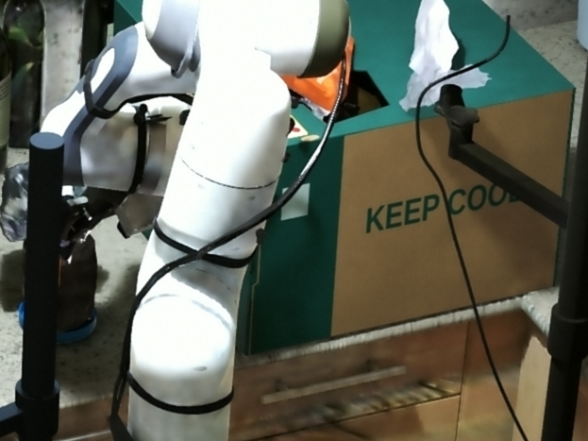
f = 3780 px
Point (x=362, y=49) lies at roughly 15.5 ft from the camera.
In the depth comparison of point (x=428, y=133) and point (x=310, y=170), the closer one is point (x=310, y=170).
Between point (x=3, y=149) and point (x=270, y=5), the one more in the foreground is point (x=270, y=5).
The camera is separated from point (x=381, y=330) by 15.5 ft.
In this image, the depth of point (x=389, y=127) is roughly 15.0 ft.
